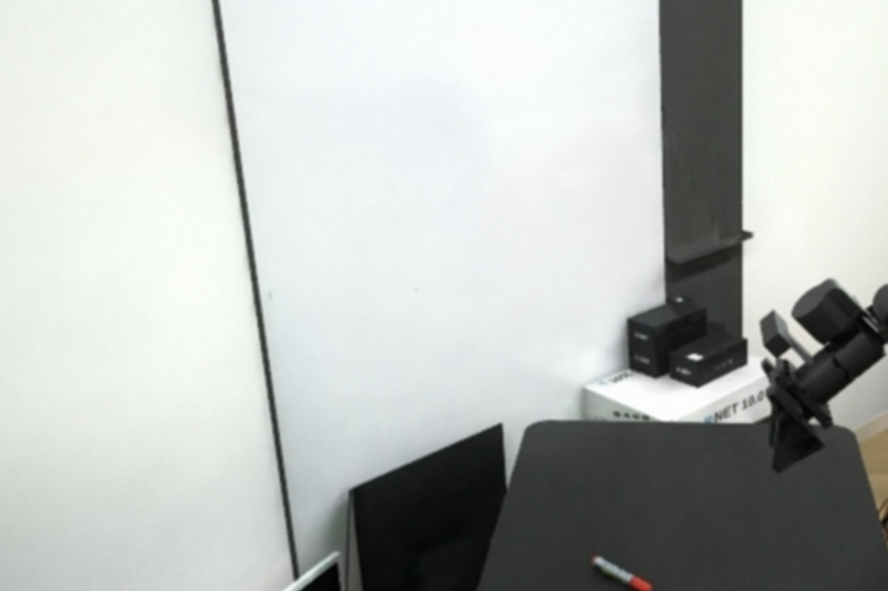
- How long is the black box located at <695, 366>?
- 0.8 ft
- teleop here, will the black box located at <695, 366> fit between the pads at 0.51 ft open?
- yes
